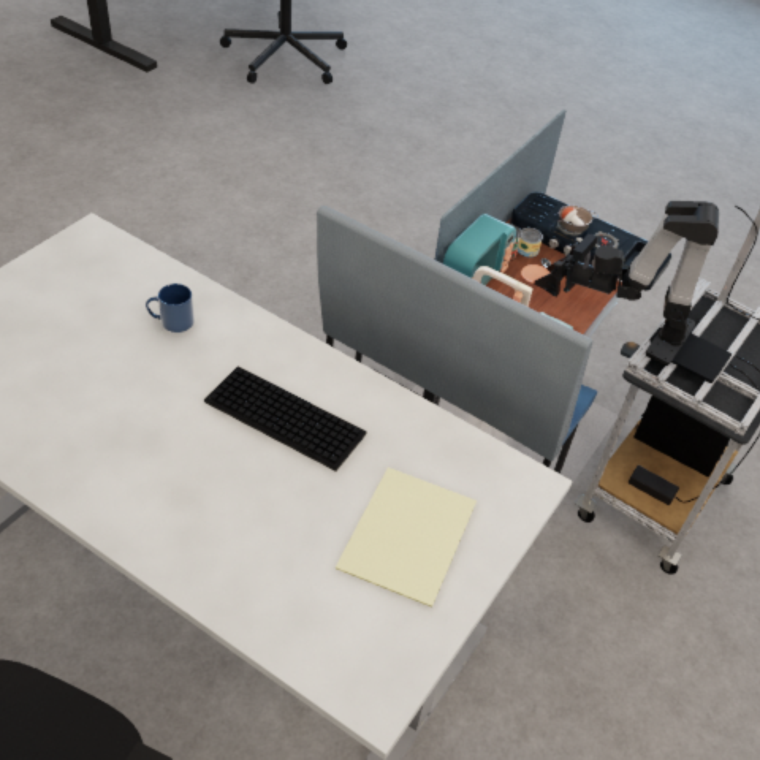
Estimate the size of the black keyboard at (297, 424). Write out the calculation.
Real size ≈ 35.5 cm
Edge pixels: (220, 384), (352, 452)
Size in pixels = √((352 - 220)² + (452 - 384)²) = 148 px
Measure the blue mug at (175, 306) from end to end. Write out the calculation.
Real size ≈ 11.1 cm
Edge pixels: (160, 291), (193, 324)
Size in pixels = √((193 - 160)² + (324 - 291)²) = 47 px
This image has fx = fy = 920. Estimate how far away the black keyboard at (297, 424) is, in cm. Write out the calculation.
Distance = focal length · real size / size in pixels = 920 · 35.5 / 148 = 220.7 cm
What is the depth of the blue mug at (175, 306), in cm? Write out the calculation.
Distance = focal length · real size / size in pixels = 920 · 11.1 / 47 = 217.3 cm
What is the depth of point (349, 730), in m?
1.64
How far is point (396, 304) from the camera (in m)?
2.40
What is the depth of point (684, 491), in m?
2.79
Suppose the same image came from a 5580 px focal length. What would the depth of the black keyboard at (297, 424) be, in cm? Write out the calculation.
Distance = focal length · real size / size in pixels = 5580 · 35.5 / 148 = 1338.4 cm
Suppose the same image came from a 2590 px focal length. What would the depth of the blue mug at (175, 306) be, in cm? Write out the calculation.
Distance = focal length · real size / size in pixels = 2590 · 11.1 / 47 = 611.7 cm
